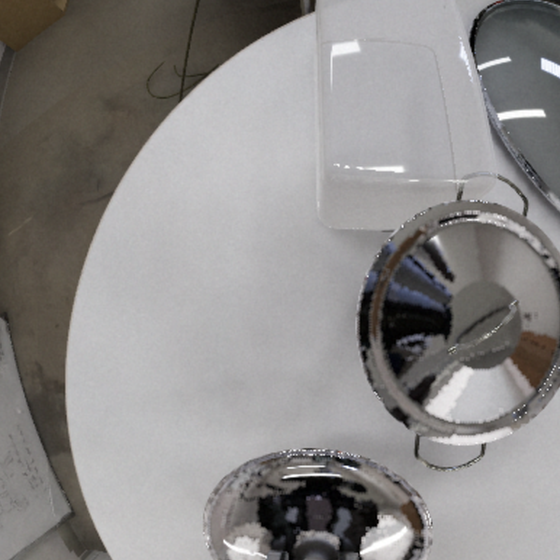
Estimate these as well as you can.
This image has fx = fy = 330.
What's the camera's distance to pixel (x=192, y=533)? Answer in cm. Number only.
19.6
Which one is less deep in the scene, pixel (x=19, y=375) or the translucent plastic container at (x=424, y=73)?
translucent plastic container at (x=424, y=73)
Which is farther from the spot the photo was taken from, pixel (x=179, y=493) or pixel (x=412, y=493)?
pixel (x=179, y=493)
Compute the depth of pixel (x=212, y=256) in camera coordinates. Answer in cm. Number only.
20.1
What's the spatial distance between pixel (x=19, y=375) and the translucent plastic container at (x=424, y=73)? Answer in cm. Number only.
158.7
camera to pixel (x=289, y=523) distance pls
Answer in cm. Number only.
9.2
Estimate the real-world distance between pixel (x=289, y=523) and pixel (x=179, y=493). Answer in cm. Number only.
14.8
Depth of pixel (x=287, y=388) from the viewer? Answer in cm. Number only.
18.9
